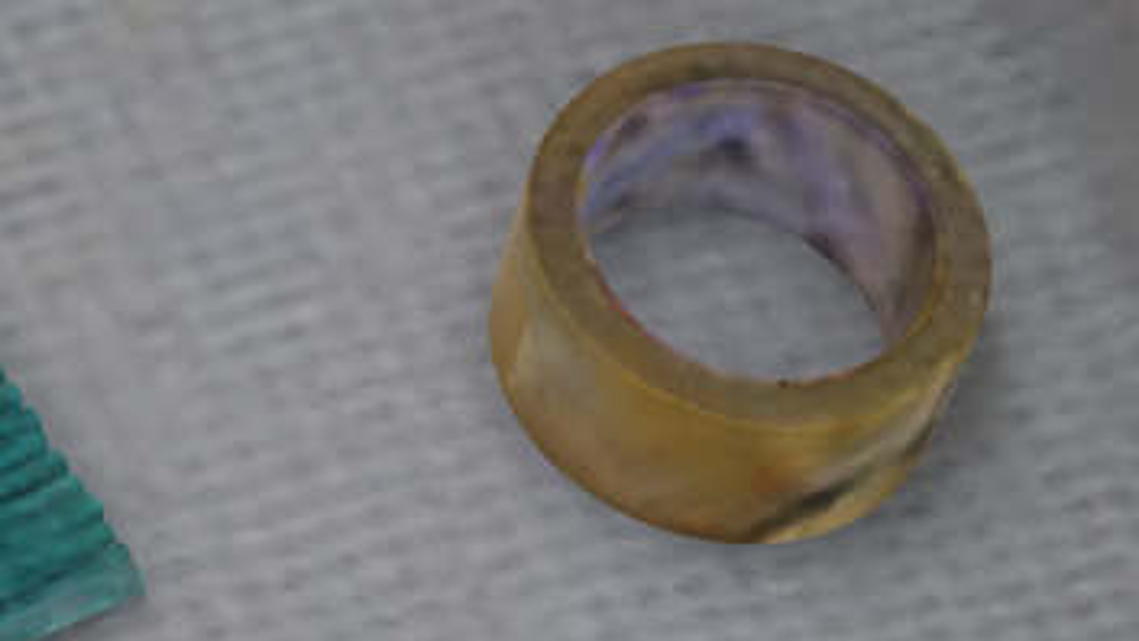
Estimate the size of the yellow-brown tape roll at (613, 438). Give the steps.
True span ≈ 10.9 cm
Edges: (661, 530), (819, 58)
Span in pixels = √((819 - 661)² + (530 - 58)²) = 498 px
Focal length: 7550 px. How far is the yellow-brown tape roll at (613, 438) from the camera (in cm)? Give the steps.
Distance = focal length × true span / span in pixels = 7550 × 10.9 / 498 = 165.3 cm
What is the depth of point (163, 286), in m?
1.62
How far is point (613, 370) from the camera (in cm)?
157.6
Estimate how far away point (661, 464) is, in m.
1.59
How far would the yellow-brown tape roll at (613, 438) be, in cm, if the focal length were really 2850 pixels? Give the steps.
Distance = focal length × true span / span in pixels = 2850 × 10.9 / 498 = 62.4 cm
